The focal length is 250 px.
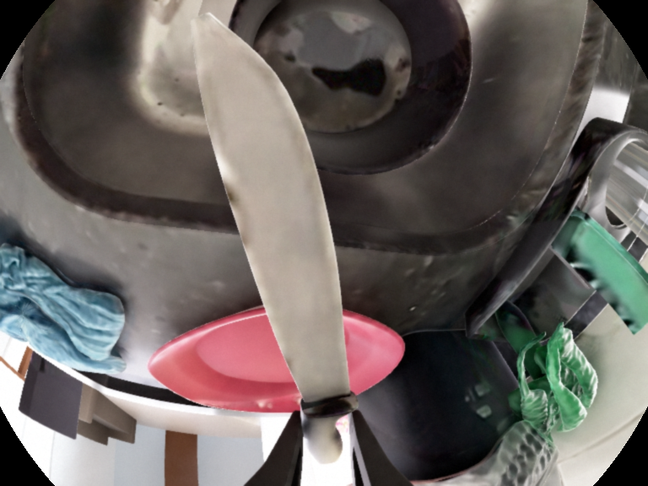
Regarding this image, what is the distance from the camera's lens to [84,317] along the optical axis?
9.8 centimetres

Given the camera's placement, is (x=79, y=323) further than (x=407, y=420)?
No

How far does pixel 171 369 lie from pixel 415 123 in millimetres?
253

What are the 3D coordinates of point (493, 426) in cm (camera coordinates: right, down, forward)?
(12.6, 13.7, 12.0)

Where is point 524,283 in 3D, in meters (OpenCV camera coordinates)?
(0.193, 0.039, 0.184)

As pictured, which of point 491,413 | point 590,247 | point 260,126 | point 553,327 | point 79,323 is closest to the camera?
point 260,126

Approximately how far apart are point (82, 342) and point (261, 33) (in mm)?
257

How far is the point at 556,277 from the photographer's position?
16.4cm

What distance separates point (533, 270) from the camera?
173 millimetres

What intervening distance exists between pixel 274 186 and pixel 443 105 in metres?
0.162

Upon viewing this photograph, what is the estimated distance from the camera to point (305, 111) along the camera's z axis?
18.8 centimetres

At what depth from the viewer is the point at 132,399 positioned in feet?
0.619

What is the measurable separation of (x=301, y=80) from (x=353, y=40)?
5.5 cm

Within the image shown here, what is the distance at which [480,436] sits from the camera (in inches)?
4.38

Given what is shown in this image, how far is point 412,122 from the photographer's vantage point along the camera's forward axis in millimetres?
168

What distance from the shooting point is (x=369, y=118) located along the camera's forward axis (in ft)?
0.656

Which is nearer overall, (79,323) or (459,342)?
(79,323)
